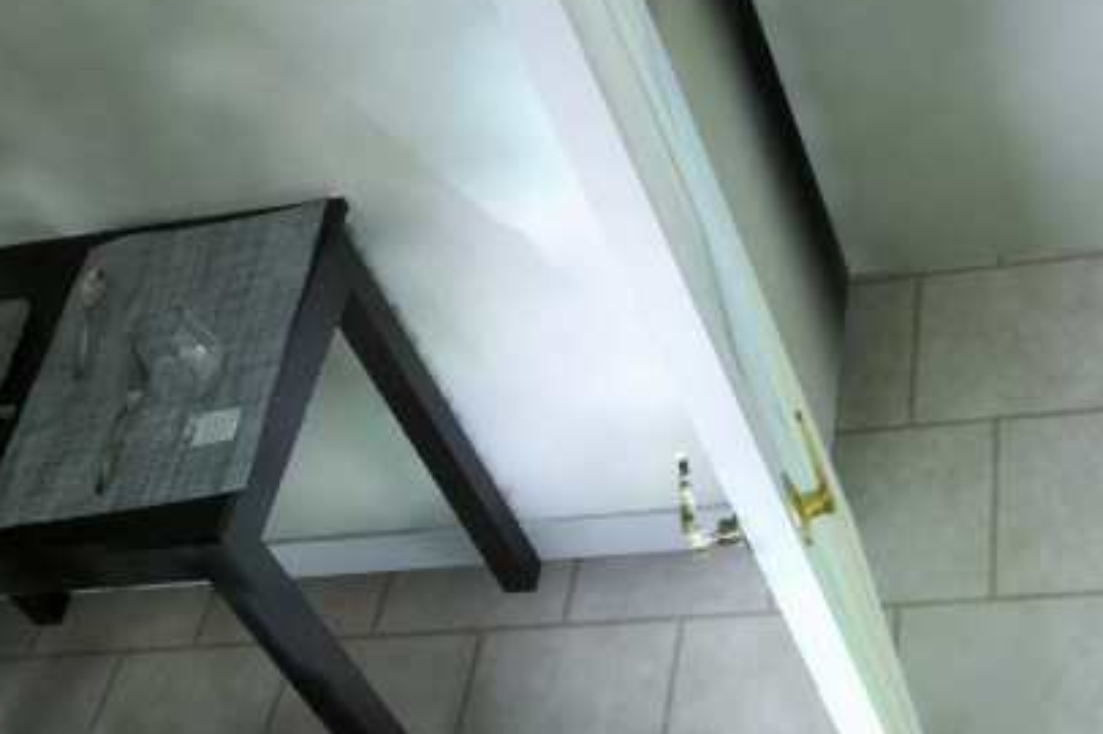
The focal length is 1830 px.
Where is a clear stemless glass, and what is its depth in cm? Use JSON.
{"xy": [196, 362], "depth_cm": 197.4}
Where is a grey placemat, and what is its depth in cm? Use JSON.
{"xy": [267, 284], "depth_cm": 214.7}
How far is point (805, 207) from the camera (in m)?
2.711
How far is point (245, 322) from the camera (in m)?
2.107
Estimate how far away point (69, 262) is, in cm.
230.9
